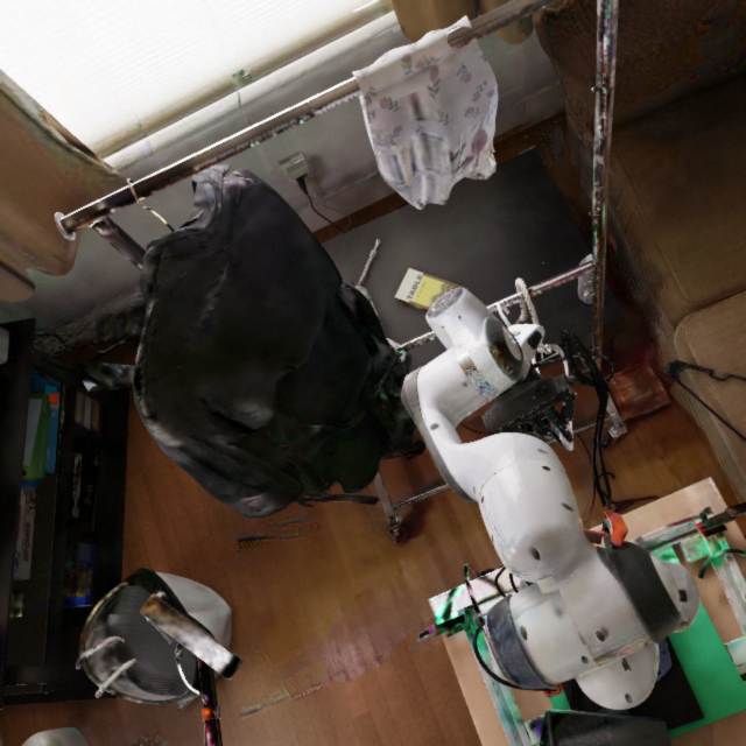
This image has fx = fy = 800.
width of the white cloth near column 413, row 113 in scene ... 0.18m
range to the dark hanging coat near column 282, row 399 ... 1.36m
